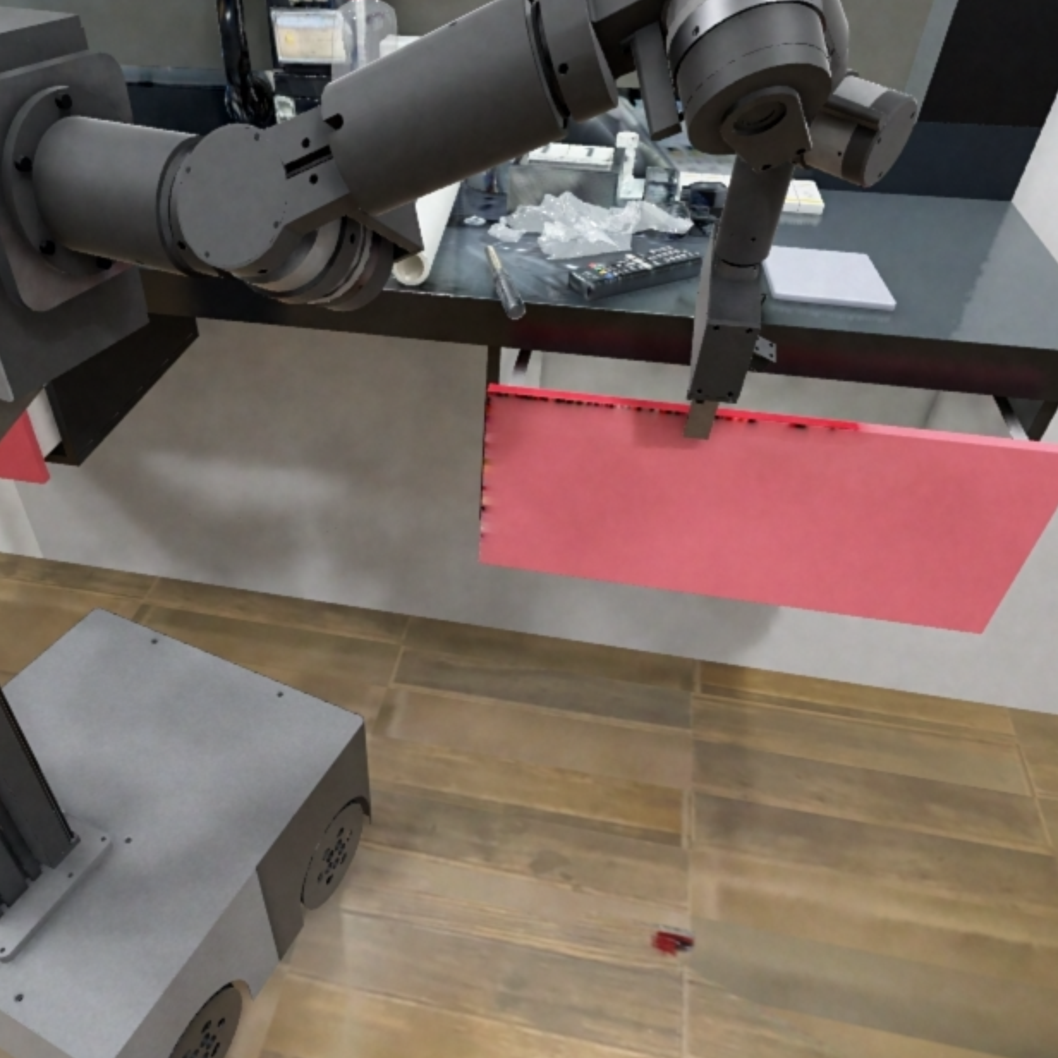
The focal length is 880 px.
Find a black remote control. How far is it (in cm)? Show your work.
Location: (644, 268)
Endpoints: (568, 287), (700, 257)
Size in pixels = sqrt((700 - 568)**2 + (287 - 257)**2) = 135 px
Actual size ~ 15.7 cm
Distance from the camera = focal length * actual size / size in pixels = 880 * 15.7 / 135 = 102.3 cm
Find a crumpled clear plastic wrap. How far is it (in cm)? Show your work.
Location: (576, 239)
Endpoints: (493, 235), (666, 211)
Size in pixels = sqrt((666 - 493)**2 + (235 - 211)**2) = 175 px
Actual size ~ 20.1 cm
Distance from the camera = focal length * actual size / size in pixels = 880 * 20.1 / 175 = 101.1 cm
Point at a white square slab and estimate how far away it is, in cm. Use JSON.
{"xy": [854, 268], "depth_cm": 98.6}
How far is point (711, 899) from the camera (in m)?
1.45
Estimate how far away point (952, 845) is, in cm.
152.0
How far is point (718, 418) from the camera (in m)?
0.90
